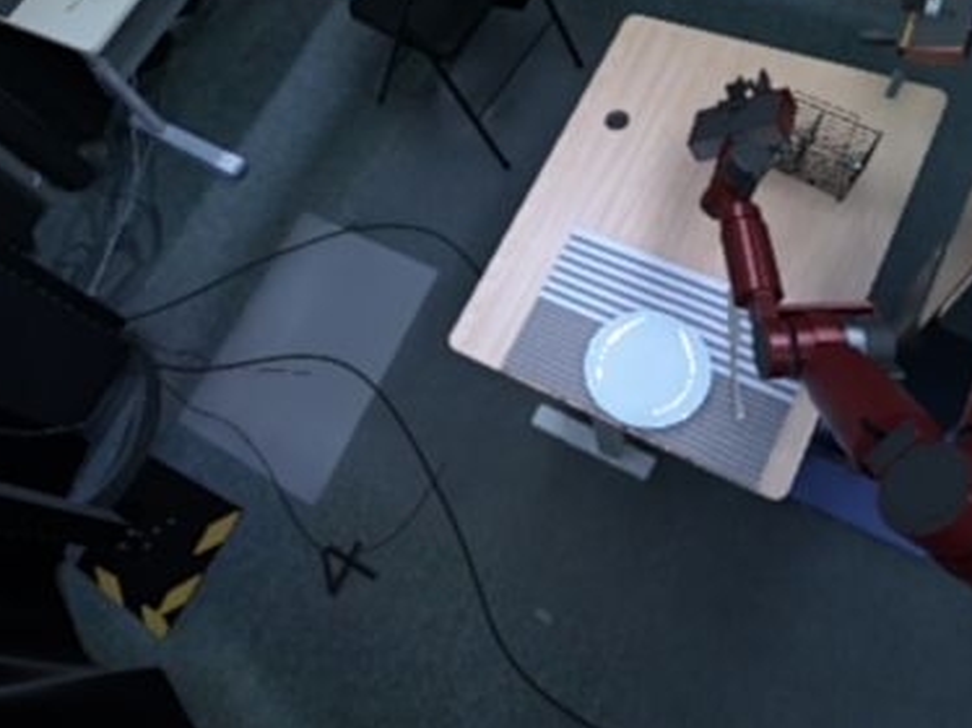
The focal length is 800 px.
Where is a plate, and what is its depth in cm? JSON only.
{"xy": [677, 370], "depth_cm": 131.9}
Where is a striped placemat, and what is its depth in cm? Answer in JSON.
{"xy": [625, 276], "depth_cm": 141.7}
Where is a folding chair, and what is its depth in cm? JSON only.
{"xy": [427, 6], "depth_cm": 211.3}
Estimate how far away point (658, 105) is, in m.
1.546
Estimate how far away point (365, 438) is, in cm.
209.3
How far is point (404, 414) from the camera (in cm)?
209.3
